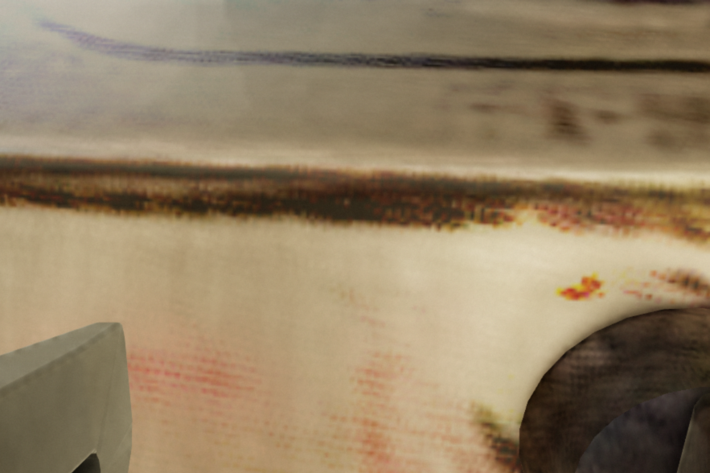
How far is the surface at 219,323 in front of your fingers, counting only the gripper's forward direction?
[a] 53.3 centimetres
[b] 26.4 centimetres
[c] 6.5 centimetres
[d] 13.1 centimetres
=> c
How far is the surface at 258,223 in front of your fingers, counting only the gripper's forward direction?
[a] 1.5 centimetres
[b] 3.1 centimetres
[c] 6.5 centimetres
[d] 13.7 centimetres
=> c
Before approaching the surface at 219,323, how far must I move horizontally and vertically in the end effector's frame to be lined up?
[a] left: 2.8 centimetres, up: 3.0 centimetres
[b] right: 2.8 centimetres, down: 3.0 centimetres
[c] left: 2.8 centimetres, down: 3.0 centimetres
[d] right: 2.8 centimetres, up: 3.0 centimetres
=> c
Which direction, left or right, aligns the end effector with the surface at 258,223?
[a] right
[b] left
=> b
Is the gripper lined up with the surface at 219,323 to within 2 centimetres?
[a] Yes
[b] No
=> b
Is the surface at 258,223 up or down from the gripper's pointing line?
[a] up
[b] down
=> b
